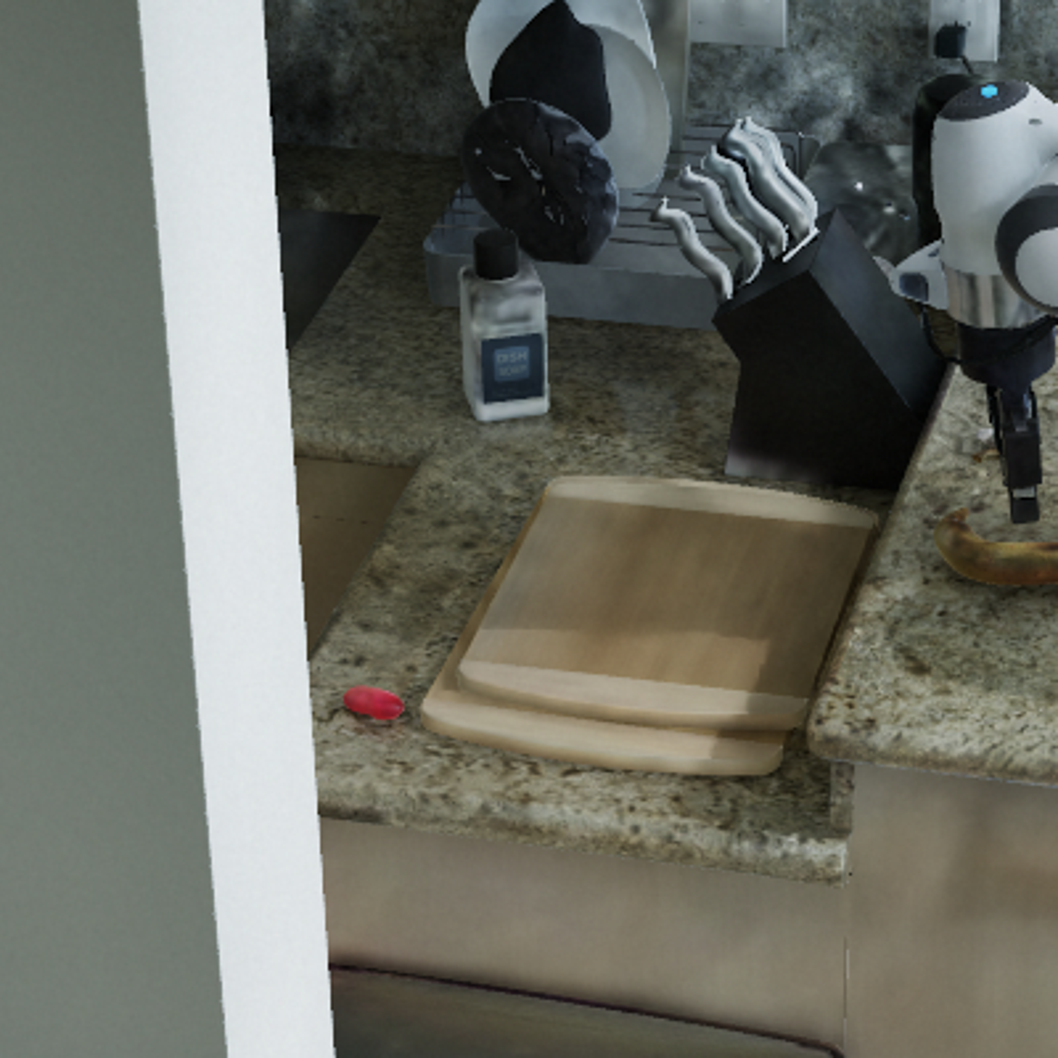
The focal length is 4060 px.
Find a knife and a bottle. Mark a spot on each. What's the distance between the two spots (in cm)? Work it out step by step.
Knife: pixel (733, 173), depth ≈ 357.8 cm
Bottle: pixel (509, 310), depth ≈ 374.1 cm
Gap across the image ≈ 21.7 cm
Depth gap = 374.1 - 357.8 = 16.3 cm
Straight-line distance = √(gap across the image² + depth gap²) = √(21.7² + 16.3²) = 27.1 cm
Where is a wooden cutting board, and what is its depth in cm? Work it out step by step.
Pixel: (607, 567)
Edges: (503, 580), (838, 628)
Apparent size = √((838 - 503)² + (628 - 580)²) = 338 px
Physical size ≈ 29.2 cm
Distance from the camera = focal length × physical size / apparent size = 4060 × 29.2 / 338 = 350.7 cm
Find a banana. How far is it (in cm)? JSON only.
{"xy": [956, 535], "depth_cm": 326.8}
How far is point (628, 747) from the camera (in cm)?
327.0
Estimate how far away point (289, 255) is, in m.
4.31
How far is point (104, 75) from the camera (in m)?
1.51
